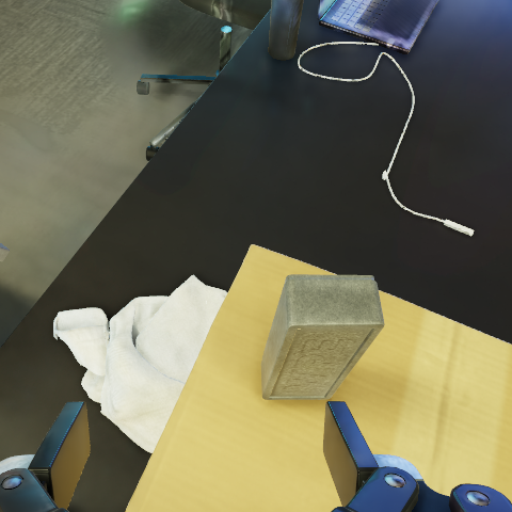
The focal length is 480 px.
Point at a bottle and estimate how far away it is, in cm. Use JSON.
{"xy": [280, 30], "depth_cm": 91.7}
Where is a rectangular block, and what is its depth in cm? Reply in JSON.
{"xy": [303, 321], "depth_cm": 24.0}
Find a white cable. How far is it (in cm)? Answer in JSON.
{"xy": [468, 232], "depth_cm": 74.8}
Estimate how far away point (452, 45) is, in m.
1.020
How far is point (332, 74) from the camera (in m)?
0.956
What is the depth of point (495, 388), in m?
0.352
